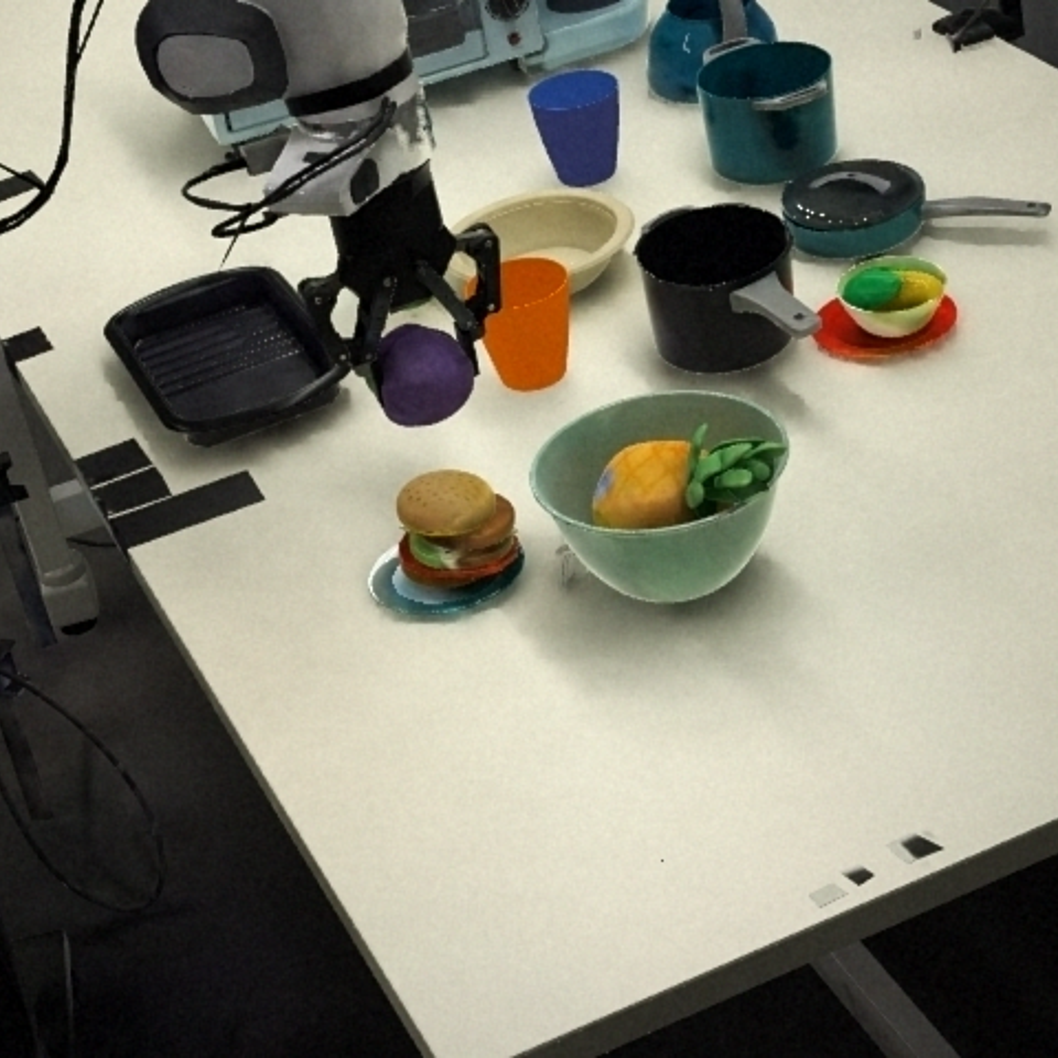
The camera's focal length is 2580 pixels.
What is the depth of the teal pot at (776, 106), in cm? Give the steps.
Real size: about 11.0 cm
Edges: (700, 115), (835, 105)
Size in pixels = sqrt((835 - 700)^2 + (115 - 105)^2) = 135 px
Distance = focal length * real size / size in pixels = 2580 * 11.0 / 135 = 210.2 cm
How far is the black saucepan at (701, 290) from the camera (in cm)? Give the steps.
Real size: about 10.9 cm
Edges: (648, 309), (791, 261)
Size in pixels = sqrt((791 - 648)^2 + (309 - 261)^2) = 151 px
Distance = focal length * real size / size in pixels = 2580 * 10.9 / 151 = 186.2 cm
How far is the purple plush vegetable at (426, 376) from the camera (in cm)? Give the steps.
Real size: about 7.0 cm
Edges: (422, 326), (430, 425)
Size in pixels = sqrt((430 - 422)^2 + (425 - 326)^2) = 99 px
Distance = focal length * real size / size in pixels = 2580 * 7.0 / 99 = 182.4 cm
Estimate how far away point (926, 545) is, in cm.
167.2
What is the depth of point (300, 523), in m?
1.840
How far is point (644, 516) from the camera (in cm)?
163.5
